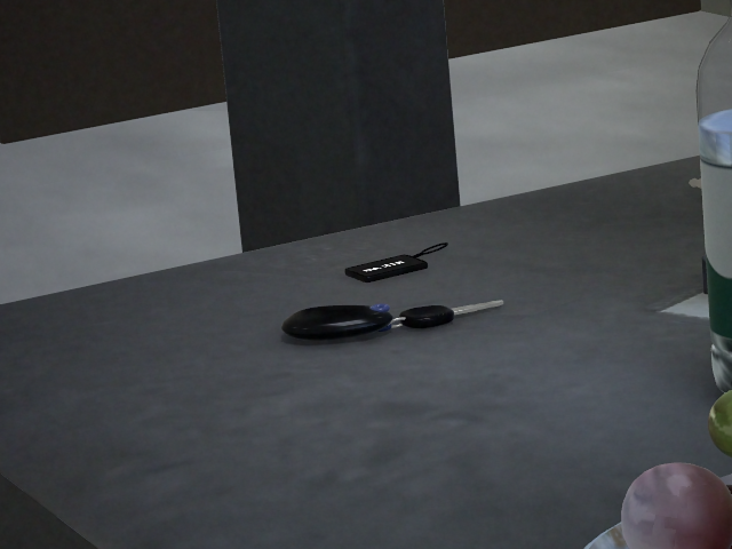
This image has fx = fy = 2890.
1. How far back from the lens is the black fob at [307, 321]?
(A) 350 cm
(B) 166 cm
(B) 166 cm
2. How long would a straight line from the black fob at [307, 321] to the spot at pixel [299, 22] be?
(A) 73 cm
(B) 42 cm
(B) 42 cm
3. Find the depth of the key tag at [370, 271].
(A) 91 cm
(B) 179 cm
(B) 179 cm
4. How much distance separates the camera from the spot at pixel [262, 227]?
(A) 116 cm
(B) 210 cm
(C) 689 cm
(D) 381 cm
(B) 210 cm
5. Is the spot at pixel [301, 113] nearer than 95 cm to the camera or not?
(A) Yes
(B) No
(B) No
